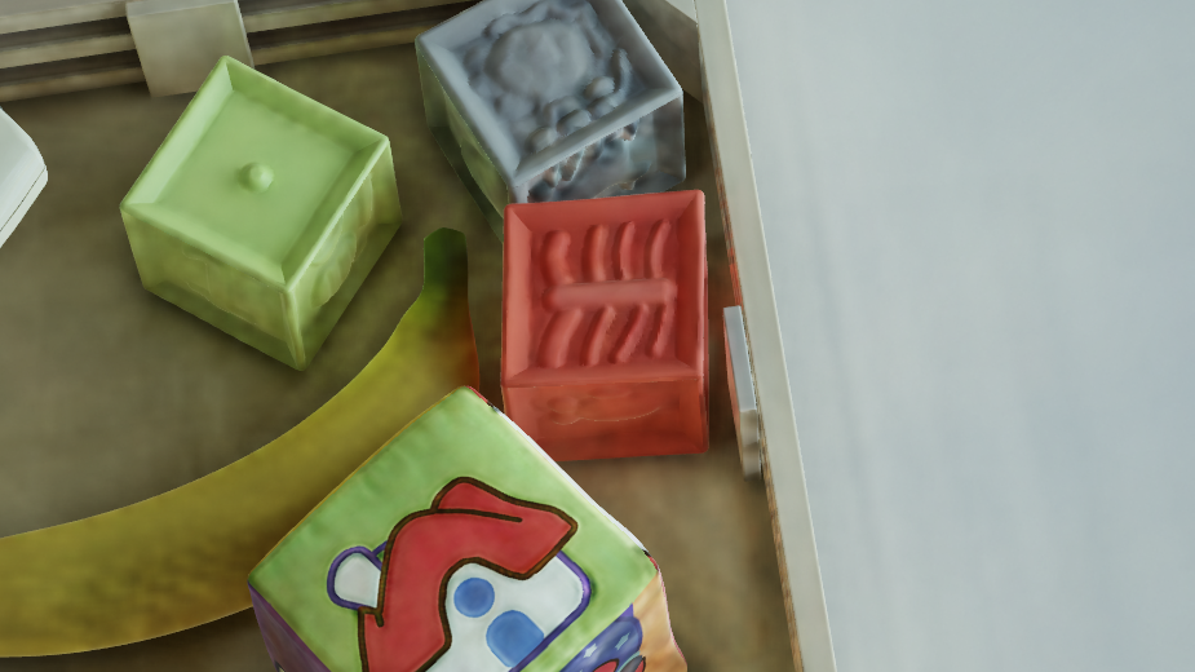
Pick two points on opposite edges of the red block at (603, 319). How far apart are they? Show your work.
Physical size: about 7.4 cm
Edges: (602, 197), (605, 458)
Size in the image = sqrt((605 - 602)^2 + (458 - 197)^2) = 261 px
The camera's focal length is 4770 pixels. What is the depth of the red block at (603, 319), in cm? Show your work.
Depth = focal length * physical size / size in the image = 4770 * 7.4 / 261 = 135.2 cm
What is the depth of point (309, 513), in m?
1.216
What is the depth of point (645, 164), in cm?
131.6
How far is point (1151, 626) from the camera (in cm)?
127.4
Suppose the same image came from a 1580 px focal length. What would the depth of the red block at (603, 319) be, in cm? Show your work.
Depth = focal length * physical size / size in the image = 1580 * 7.4 / 261 = 44.8 cm
